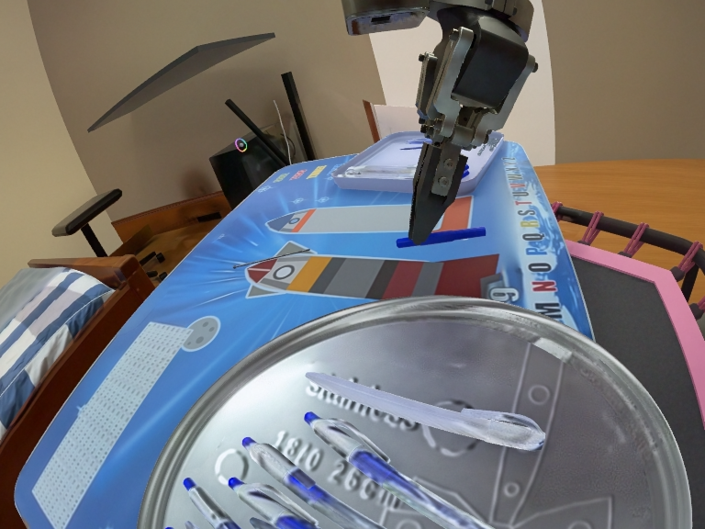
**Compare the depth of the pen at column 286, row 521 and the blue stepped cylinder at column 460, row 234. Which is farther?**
The blue stepped cylinder

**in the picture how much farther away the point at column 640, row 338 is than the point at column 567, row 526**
24.3 centimetres

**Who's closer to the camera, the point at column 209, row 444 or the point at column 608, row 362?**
The point at column 608, row 362

